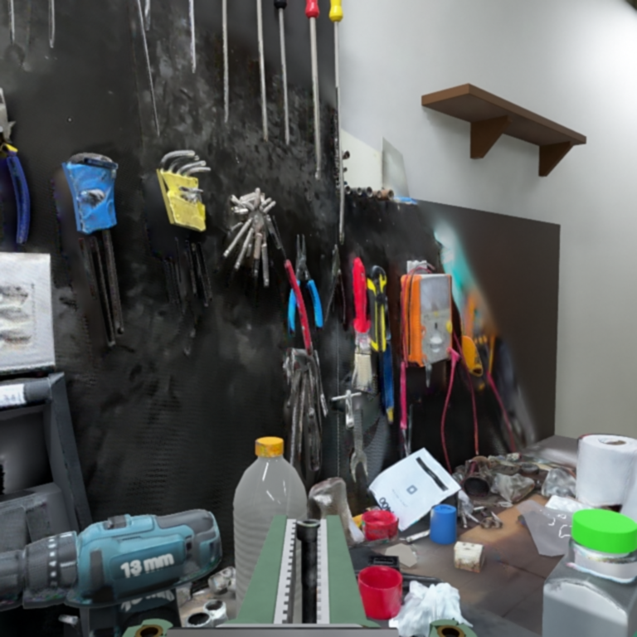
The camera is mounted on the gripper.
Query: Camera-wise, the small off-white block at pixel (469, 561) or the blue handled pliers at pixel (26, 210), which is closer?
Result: The blue handled pliers
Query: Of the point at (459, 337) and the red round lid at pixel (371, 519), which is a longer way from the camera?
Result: The point at (459, 337)
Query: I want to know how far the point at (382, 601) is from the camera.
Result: Roughly 26.0 inches
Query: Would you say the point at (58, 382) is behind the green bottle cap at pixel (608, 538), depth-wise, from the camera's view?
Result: Yes
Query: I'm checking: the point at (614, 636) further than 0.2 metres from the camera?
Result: Yes
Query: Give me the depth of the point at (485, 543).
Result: Roughly 33.9 inches
